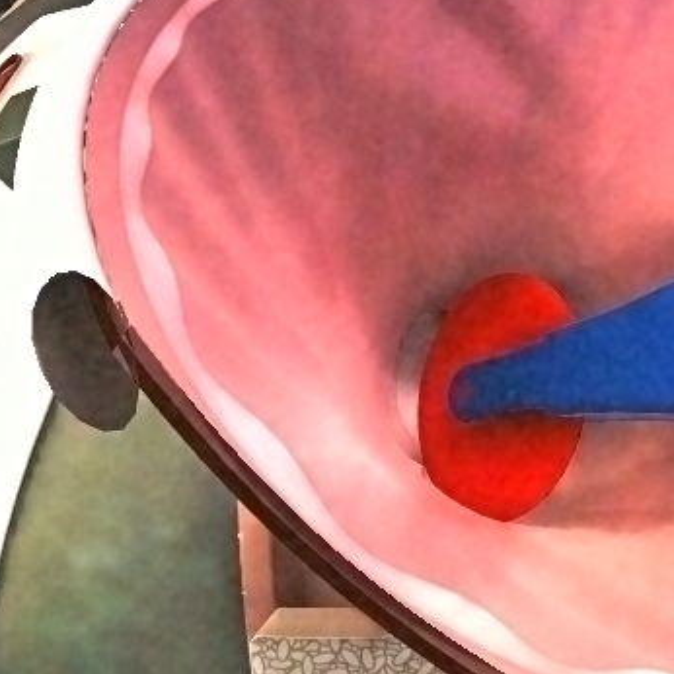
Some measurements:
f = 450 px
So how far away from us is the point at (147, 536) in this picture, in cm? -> 11.8 cm
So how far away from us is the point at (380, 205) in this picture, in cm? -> 9.3 cm
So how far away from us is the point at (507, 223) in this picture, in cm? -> 10.6 cm
